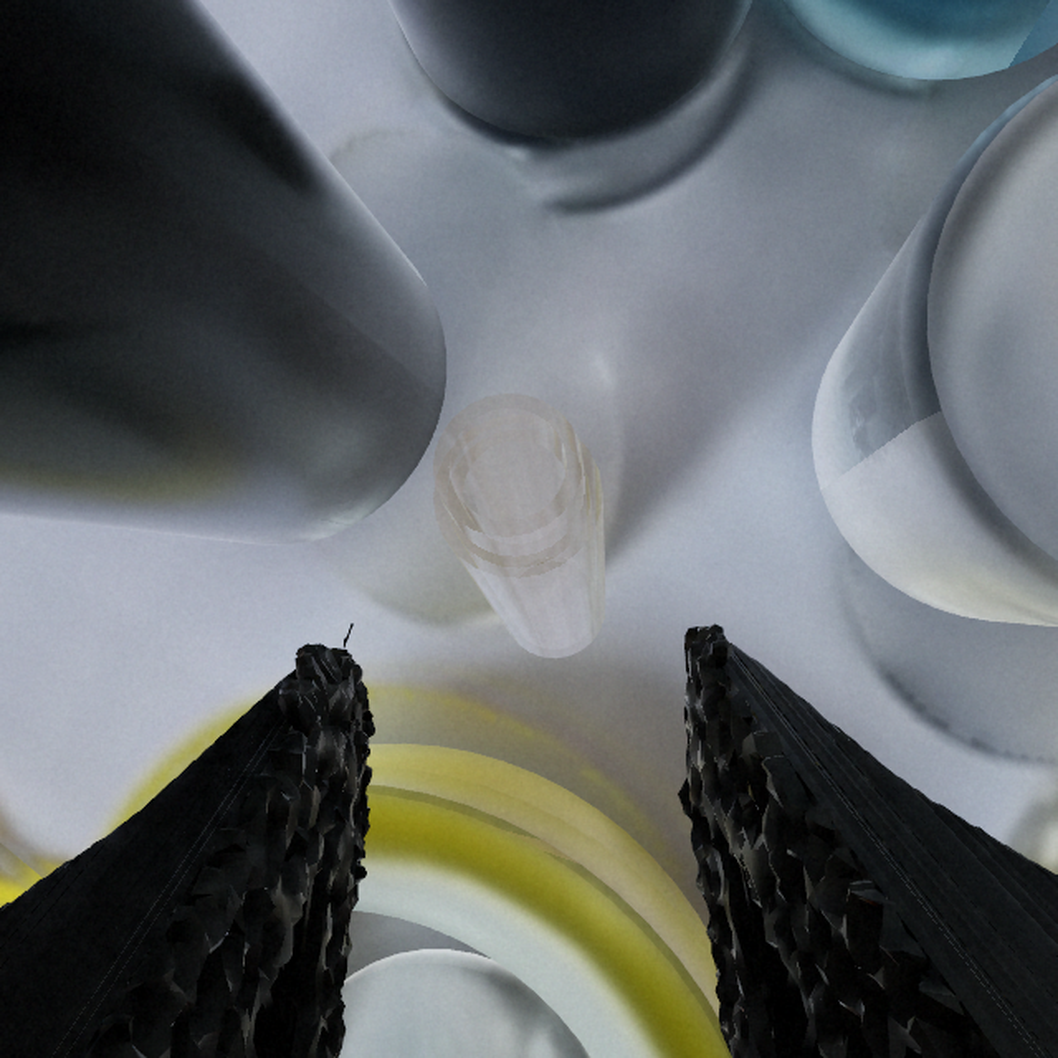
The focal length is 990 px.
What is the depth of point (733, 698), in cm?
8.1
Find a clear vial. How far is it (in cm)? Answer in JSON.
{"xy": [552, 576], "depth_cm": 10.0}
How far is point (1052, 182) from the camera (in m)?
0.089
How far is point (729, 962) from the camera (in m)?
0.085
